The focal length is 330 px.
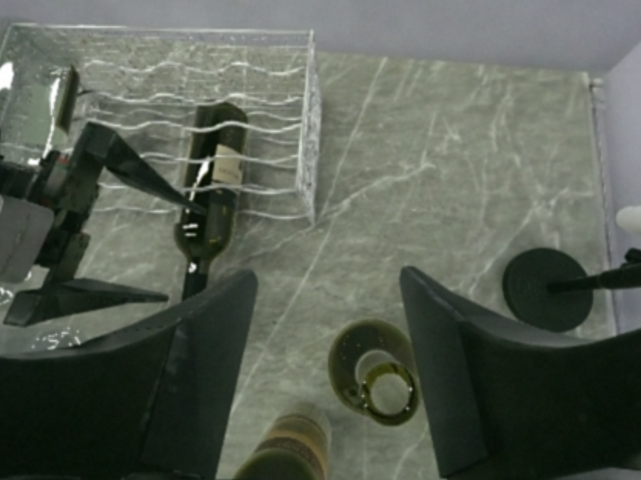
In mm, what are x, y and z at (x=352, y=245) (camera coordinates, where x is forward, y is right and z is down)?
(482, 49, 7)

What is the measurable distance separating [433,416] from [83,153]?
0.255 m

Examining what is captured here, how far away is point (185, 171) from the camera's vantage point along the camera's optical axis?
17.57 inches

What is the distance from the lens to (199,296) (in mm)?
110

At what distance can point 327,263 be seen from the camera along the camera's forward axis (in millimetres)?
478

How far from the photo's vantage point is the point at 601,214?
48.6 centimetres

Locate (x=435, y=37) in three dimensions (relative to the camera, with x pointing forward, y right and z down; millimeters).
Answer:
(515, 186, -324)

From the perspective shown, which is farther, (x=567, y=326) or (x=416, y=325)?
(x=567, y=326)

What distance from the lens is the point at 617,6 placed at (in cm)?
42.0

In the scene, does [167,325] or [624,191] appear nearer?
[167,325]

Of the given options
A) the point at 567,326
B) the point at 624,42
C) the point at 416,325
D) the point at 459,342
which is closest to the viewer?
the point at 459,342

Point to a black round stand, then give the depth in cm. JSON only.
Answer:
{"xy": [533, 296], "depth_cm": 42.6}

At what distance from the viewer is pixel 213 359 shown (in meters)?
0.109

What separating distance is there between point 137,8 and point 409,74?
456 mm

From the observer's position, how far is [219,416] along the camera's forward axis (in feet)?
0.372

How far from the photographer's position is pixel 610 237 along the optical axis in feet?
1.536

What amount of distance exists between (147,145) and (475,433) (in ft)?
1.954

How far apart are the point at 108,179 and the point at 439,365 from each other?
1.912 ft
